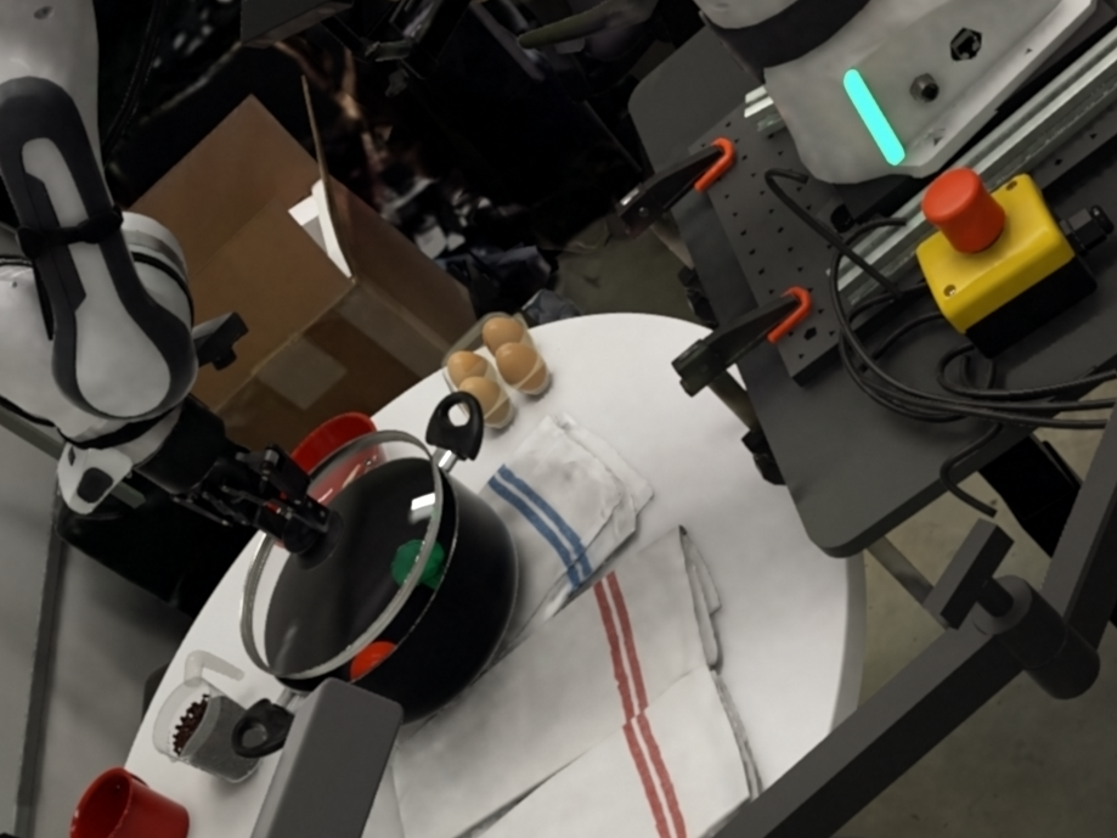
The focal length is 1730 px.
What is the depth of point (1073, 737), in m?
1.94
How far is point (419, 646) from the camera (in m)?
1.47
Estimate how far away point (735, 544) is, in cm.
141.4
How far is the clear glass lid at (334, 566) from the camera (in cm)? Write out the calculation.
Actual size ≈ 24.2 cm
Edge pixels: (270, 674), (413, 435)
Size in pixels = sqrt((413 - 270)^2 + (674 - 435)^2) = 279 px
Depth = focal length * actual size / size in pixels = 1730 * 24.2 / 279 = 150.1 cm
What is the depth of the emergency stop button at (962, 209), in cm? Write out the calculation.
Actual size ≈ 4.8 cm
Edge pixels: (938, 178), (988, 244)
Size in pixels = sqrt((988 - 938)^2 + (244 - 178)^2) = 83 px
Depth = focal length * actual size / size in pixels = 1730 * 4.8 / 83 = 100.0 cm
